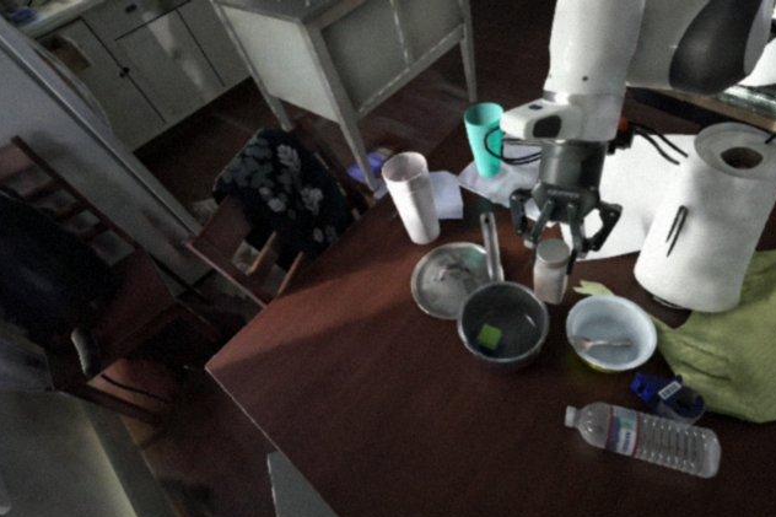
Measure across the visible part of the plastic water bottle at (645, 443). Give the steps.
True size ≈ 6.3 cm
Opposite edges: (641, 459), (653, 415)
Apparent size = √((653 − 641)² + (459 − 415)²) = 46 px
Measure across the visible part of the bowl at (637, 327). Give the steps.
True size ≈ 13.7 cm
Opposite edges: (567, 333), (656, 333)
Apparent size = 656 − 567 = 89 px
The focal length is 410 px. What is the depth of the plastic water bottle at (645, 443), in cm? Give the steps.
Distance from the camera = focal length × true size / apparent size = 410 × 6.3 / 46 = 56.2 cm
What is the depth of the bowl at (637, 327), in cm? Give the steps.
Distance from the camera = focal length × true size / apparent size = 410 × 13.7 / 89 = 63.1 cm
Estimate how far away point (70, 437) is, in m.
1.349
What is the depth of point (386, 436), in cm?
69.2
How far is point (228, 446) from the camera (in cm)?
152.9
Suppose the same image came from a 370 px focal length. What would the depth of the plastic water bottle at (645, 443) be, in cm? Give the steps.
Distance from the camera = focal length × true size / apparent size = 370 × 6.3 / 46 = 50.7 cm
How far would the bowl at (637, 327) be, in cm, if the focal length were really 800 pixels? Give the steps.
Distance from the camera = focal length × true size / apparent size = 800 × 13.7 / 89 = 123.1 cm
